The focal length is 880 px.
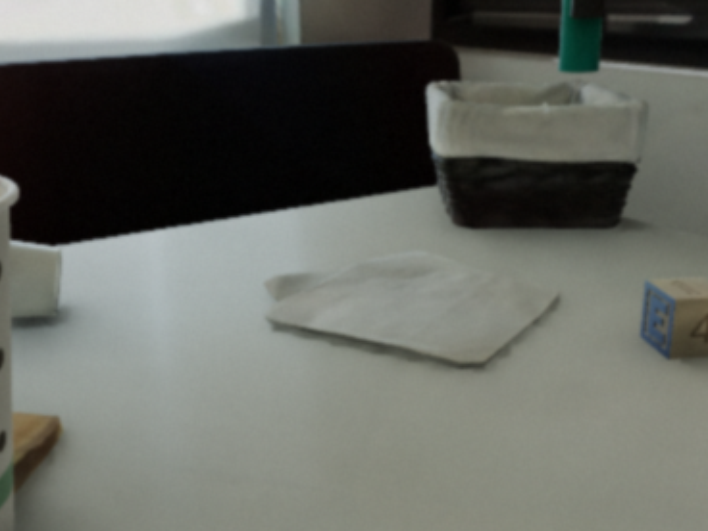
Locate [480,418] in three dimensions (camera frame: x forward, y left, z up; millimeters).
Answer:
(356, -51, -62)

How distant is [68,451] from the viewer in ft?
1.088

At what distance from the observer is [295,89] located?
1247mm

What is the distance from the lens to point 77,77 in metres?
1.100

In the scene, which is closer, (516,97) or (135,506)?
(135,506)

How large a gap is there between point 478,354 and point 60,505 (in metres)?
0.199

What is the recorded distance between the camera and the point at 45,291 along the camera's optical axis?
45.4cm

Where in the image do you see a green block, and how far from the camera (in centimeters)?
[585, 54], 63.4 centimeters

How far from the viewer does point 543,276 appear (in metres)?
0.532

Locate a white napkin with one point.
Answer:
(389, 304)

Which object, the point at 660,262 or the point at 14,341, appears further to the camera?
the point at 660,262

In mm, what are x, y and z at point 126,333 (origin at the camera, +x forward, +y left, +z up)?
(448, 117, -35)

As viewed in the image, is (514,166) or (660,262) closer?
(660,262)

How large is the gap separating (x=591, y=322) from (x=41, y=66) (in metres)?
0.857

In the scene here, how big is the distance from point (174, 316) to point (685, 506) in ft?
0.911

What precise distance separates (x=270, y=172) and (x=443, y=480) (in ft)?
3.174

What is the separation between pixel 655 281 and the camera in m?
0.426

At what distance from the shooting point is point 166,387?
385mm

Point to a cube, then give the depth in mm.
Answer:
(695, 324), 407 mm

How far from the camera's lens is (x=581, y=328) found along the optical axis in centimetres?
45.0

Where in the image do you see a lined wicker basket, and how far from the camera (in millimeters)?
(518, 152), 606 millimeters
